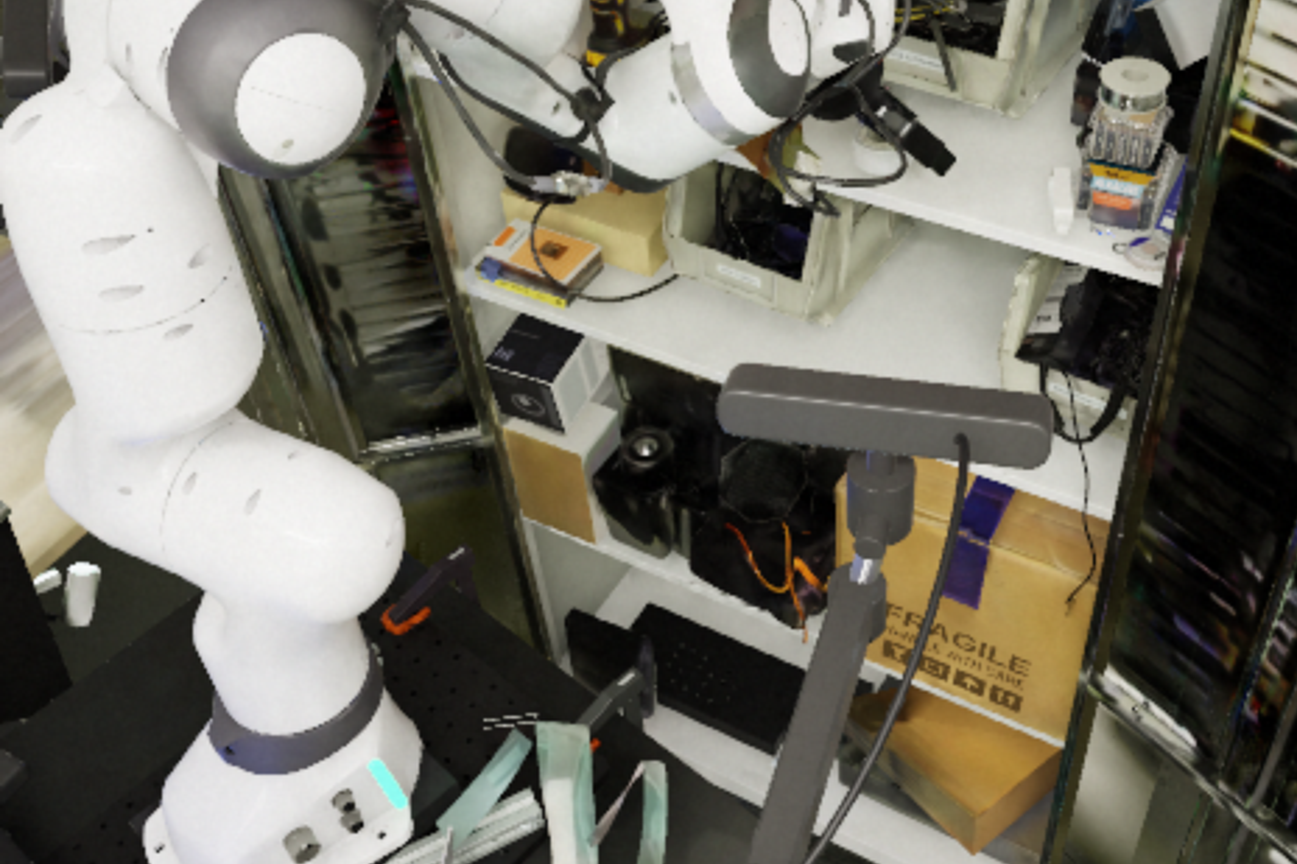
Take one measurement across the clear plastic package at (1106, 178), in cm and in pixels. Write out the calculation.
Actual size: about 8.3 cm
Opposite edges: (1071, 171), (1164, 190)
Apparent size = sqrt((1164 - 1071)^2 + (190 - 171)^2) = 95 px
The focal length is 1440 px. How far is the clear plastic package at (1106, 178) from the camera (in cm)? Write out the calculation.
Depth = focal length * actual size / apparent size = 1440 * 8.3 / 95 = 125.8 cm
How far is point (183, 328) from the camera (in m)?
0.792
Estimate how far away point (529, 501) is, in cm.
205.5
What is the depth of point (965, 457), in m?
0.714
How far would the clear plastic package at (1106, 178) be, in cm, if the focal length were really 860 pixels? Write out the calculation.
Depth = focal length * actual size / apparent size = 860 * 8.3 / 95 = 75.1 cm
